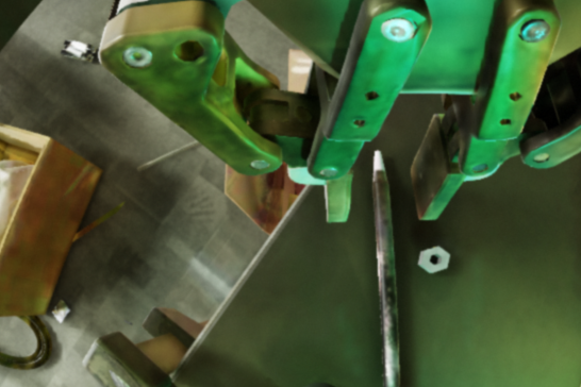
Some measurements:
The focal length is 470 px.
Prompt: How far does the hand need to go straight ahead to be even with the stylus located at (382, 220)? Use cm. Round it. Return JSON.
Response: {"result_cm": 1}

Prompt: Sideways adjustment for point (299, 295)? Use cm. Round it. Return JSON. Count right as positive.
Response: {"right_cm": -3}

Prompt: In the end effector frame, what up/down move lines me up with point (299, 295)? Use cm. Round it. Return JSON. Positive means down.
Response: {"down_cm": 3}

